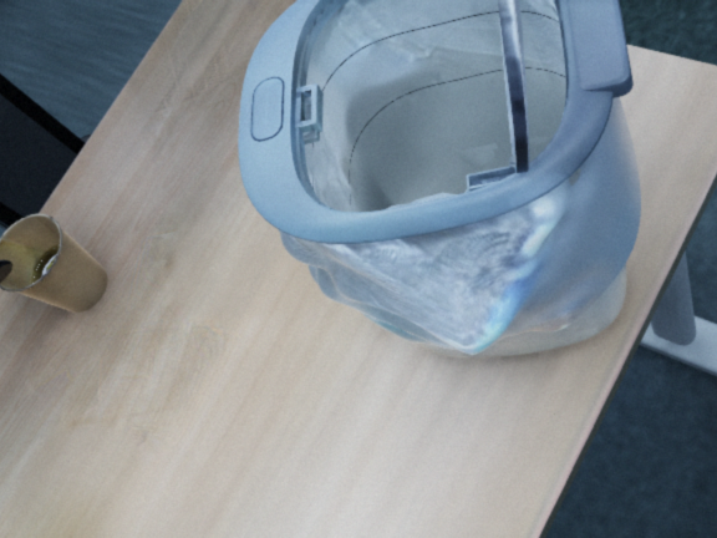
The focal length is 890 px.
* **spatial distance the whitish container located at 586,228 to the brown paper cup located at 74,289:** 20 inches
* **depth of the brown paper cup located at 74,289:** 32 inches
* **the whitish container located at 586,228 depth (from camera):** 19 inches
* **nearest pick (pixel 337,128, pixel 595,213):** pixel 595,213
